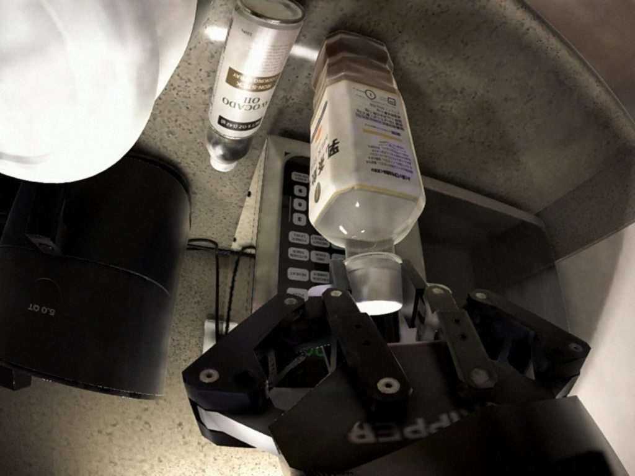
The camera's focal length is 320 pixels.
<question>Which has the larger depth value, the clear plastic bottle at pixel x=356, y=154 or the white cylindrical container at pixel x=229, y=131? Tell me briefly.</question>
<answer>The white cylindrical container, by depth.</answer>
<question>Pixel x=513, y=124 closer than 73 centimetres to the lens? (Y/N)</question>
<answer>Y</answer>
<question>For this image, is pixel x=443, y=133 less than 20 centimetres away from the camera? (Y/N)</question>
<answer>N</answer>
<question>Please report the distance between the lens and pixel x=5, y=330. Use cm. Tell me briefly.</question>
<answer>21.1 centimetres.</answer>
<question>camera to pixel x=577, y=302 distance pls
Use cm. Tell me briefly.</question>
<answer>About 39.7 centimetres.</answer>
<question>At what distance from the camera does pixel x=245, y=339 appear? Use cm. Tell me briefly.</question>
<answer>Maybe 9.5 centimetres.</answer>
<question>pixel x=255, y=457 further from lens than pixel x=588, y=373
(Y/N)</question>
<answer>Y</answer>
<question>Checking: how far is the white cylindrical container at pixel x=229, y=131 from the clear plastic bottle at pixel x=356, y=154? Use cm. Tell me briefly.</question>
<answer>~15.9 centimetres</answer>
